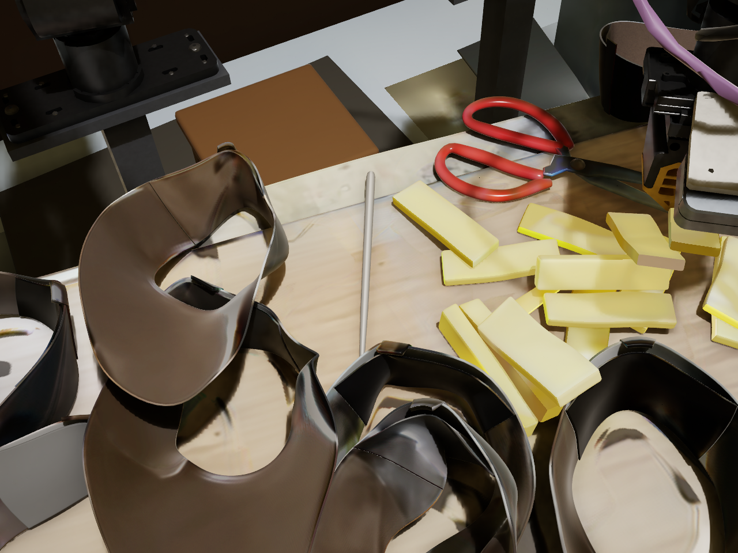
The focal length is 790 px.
<question>Depth order question: does the yellow foam strip at pixel column 635, row 241 come after the surface at column 23, row 379 going away from the camera?</question>
<answer>yes</answer>
<question>How far from the camera would you say the red handled scissors at pixel column 605, row 175 is?</question>
<answer>64.7 cm</answer>
<question>What's the depth of the surface at column 112, row 2 in this frame?</question>
<answer>62.7 cm</answer>
<question>Is the surface at column 102, row 303 in front of the surface at column 288, row 162, as seen from the camera?</question>
<answer>yes</answer>
<question>Seen from the camera, which is farther off, the surface at column 533, row 340 or the surface at column 155, row 95?</question>
<answer>the surface at column 155, row 95</answer>
